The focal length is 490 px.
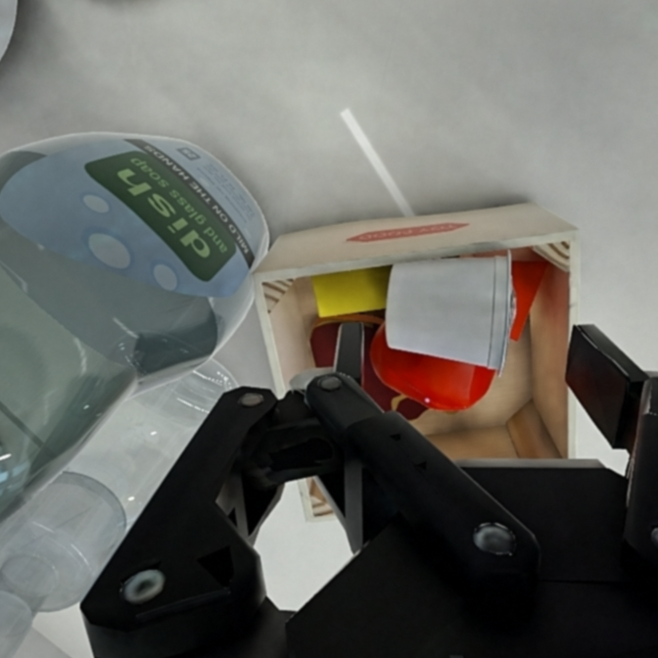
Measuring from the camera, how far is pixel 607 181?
226mm

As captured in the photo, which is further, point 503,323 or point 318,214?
point 318,214

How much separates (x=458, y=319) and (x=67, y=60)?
21.5 centimetres

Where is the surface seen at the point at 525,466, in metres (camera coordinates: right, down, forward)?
(0.039, 0.027, 0.096)

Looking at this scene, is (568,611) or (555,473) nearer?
(568,611)

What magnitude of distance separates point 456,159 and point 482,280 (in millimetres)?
86

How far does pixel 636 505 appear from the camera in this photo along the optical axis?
0.075 metres

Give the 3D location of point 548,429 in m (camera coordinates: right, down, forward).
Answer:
(0.114, 0.051, 0.249)

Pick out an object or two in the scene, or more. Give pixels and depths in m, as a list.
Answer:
- dish soap bottle (22, 271): 0.105 m
- white tapered container (470, 316): 0.173 m

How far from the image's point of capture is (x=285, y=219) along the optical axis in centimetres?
25.1

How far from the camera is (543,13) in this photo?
20.0cm

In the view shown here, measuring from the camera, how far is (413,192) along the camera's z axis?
0.783ft

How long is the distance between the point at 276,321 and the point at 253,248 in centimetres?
3.3

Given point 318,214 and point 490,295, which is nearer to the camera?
point 490,295

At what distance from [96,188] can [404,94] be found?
146 millimetres

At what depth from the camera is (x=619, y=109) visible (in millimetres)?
213

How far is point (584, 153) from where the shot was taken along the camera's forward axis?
0.222m

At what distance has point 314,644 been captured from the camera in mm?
68
